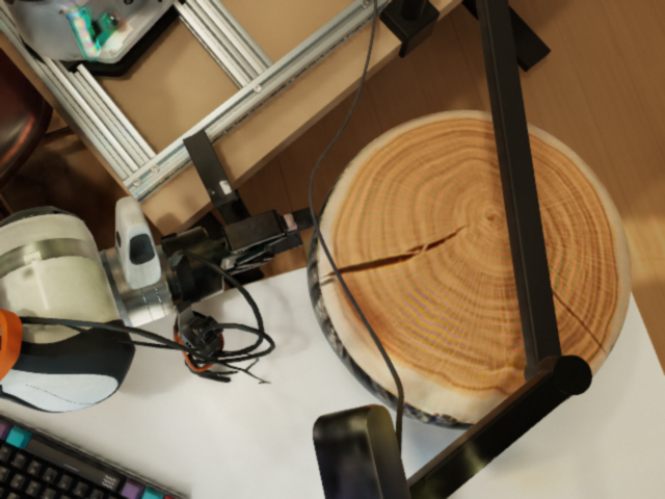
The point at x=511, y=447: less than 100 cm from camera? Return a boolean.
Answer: true
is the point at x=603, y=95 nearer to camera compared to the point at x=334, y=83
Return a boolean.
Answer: false
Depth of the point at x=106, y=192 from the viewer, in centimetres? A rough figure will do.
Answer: 154
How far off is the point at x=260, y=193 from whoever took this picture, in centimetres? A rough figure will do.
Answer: 155
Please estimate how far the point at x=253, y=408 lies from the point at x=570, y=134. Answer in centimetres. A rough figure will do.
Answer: 124
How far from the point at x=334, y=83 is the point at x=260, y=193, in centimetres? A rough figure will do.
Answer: 77
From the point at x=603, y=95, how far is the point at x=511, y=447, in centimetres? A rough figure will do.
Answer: 123
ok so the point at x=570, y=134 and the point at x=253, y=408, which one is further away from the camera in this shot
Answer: point at x=570, y=134
